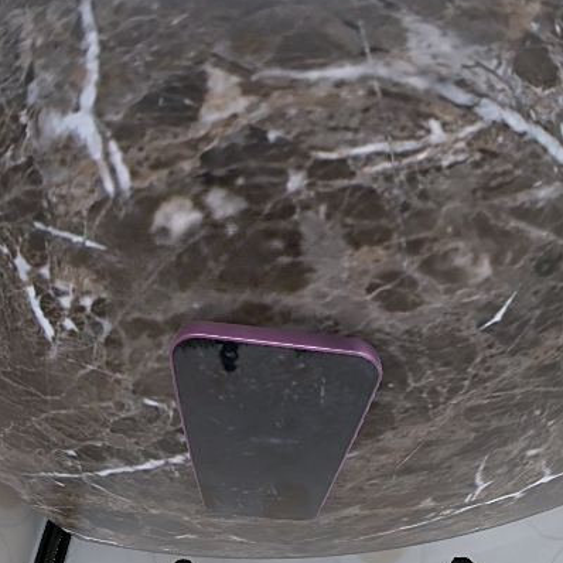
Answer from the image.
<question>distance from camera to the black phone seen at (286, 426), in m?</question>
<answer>From the lens, the black phone seen at (286, 426) is about 0.120 meters away.</answer>
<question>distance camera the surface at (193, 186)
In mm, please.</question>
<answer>The surface at (193, 186) sits 89 millimeters from the camera.</answer>
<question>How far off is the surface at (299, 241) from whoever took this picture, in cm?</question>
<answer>Looking through the camera, the surface at (299, 241) is about 9.5 centimeters away.</answer>
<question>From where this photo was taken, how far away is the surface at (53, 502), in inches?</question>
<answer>Along the camera's viewing axis, the surface at (53, 502) is 8.6 inches out.</answer>
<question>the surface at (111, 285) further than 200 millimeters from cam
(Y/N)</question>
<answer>N.</answer>
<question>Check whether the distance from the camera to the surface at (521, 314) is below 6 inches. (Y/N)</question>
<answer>Y.</answer>
